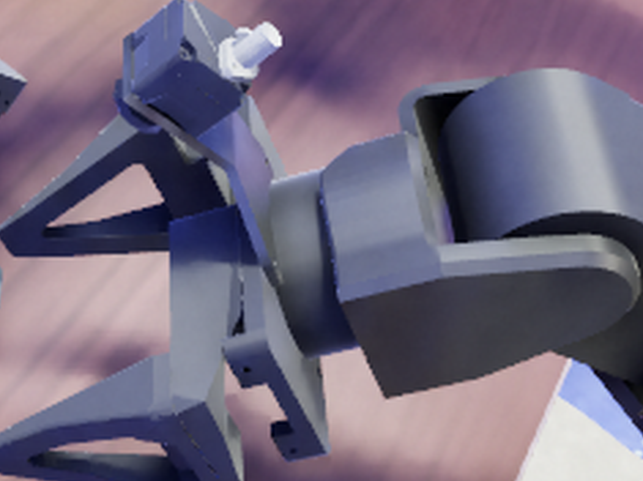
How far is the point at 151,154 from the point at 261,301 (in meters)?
0.092

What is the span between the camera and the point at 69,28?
0.679m

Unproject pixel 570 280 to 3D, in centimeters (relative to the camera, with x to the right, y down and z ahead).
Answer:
(6.8, 1.1, 39.6)

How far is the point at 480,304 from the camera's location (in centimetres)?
40.1

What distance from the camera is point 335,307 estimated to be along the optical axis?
41.5 cm

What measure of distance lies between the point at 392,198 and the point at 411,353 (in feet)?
0.156

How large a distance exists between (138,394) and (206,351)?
23 millimetres

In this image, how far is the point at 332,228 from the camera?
1.328ft

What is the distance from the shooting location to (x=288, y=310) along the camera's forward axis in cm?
41.6

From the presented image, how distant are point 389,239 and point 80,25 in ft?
1.085

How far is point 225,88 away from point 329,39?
15.46 inches

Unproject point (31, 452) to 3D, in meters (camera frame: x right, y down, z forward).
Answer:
(-0.087, 0.064, 0.418)

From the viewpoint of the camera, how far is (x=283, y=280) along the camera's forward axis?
1.357ft

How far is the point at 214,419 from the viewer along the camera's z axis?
38.4 centimetres

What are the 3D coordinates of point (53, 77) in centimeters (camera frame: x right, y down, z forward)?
(-12.5, -7.6, 65.1)

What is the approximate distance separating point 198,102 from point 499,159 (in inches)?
3.66

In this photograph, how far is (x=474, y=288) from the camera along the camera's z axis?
395 millimetres

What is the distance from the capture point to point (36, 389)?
53.3cm
